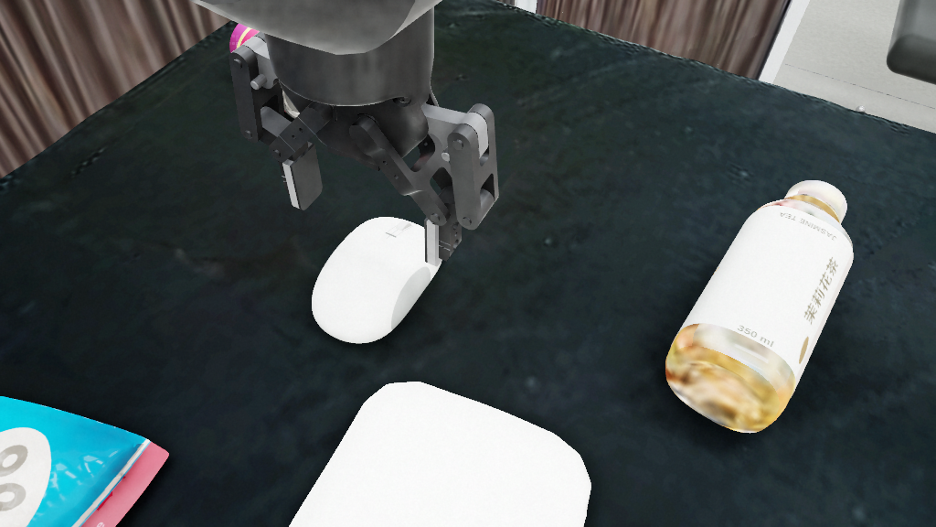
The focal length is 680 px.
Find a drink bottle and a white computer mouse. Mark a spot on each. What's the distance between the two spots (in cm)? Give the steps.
Drink bottle: at (795, 258), depth ~ 38.5 cm
White computer mouse: at (388, 274), depth ~ 41.2 cm
Offset in the image plane ~ 23.3 cm
Depth offset = 41.2 - 38.5 = 2.7 cm
Straight-line distance = sqrt(offset in the image plane**2 + depth offset**2) = sqrt(23.3**2 + 2.7**2) = 23.5 cm
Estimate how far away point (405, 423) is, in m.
0.364
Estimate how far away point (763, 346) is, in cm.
34.6
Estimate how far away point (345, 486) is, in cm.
34.2
